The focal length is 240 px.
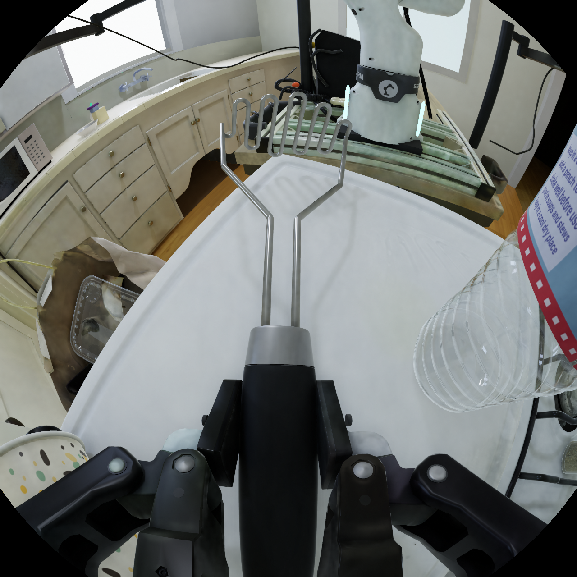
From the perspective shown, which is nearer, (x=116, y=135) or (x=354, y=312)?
(x=354, y=312)

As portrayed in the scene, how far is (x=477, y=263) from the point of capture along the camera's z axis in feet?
0.498

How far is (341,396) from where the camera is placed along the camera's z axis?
118 mm

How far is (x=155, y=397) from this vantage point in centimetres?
12.2

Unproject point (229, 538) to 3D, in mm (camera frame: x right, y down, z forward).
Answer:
(-32, 137, 78)

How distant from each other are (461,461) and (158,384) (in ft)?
0.617

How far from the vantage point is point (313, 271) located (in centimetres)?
15.8

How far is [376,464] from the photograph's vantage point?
45 mm

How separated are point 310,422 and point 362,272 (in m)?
0.106

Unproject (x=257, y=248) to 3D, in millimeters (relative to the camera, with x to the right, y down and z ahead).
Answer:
(-22, -29, 171)

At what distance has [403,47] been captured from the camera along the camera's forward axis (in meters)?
0.211

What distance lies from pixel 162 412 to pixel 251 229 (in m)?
0.142

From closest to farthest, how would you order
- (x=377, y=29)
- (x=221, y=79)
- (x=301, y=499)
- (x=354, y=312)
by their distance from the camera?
(x=301, y=499) < (x=354, y=312) < (x=377, y=29) < (x=221, y=79)

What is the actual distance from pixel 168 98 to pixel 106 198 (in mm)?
686

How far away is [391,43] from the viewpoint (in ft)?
0.695

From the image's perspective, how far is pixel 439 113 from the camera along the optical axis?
0.543 meters

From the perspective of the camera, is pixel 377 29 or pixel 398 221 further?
pixel 377 29
